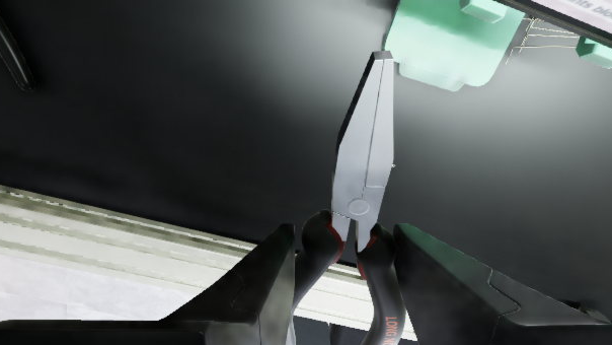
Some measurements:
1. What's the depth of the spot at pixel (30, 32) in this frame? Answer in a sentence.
It's about 19.0 centimetres away.
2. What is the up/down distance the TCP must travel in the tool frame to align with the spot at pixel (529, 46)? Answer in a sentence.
Move 5.3 centimetres up.
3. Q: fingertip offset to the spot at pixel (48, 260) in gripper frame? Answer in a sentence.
17.2 centimetres to the left, 7.0 centimetres down and 8.6 centimetres forward to get there.
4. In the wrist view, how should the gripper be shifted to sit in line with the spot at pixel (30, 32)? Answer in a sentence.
I'd say 15.8 centimetres to the left and 6.0 centimetres up.
